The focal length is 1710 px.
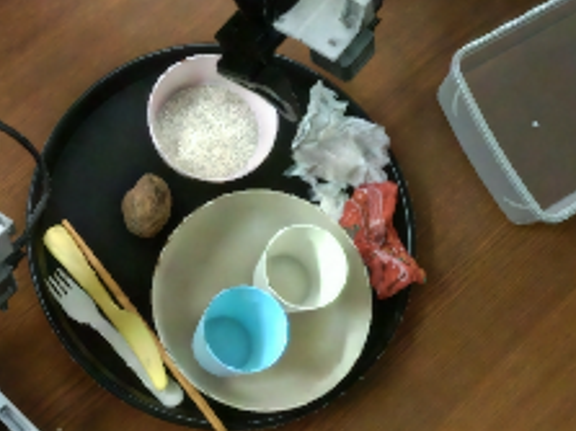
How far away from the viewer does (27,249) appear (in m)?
1.530

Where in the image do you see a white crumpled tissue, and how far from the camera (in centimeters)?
[344,150], 161.6 centimeters

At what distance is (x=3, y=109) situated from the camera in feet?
5.167

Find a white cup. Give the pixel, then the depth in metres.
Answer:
(311,264), 1.590 metres

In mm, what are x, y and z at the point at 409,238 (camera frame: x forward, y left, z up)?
(1621, -115, -22)

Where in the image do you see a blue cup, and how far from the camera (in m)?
(238, 347), 1.570 m

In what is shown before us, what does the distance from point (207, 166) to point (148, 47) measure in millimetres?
131

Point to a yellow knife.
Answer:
(145,347)

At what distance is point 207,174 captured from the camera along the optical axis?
1583 mm

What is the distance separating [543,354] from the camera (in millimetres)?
1656

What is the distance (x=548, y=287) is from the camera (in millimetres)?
1673

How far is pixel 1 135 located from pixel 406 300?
400 millimetres

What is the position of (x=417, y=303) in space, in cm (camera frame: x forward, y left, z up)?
(163.5, -12.3, -8.4)

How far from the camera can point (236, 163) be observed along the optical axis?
62.63 inches

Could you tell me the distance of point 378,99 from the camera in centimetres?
166.9

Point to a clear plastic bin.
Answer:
(533, 135)

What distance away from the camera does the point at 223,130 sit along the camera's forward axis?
1.595 m

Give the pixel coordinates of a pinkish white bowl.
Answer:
(200, 70)
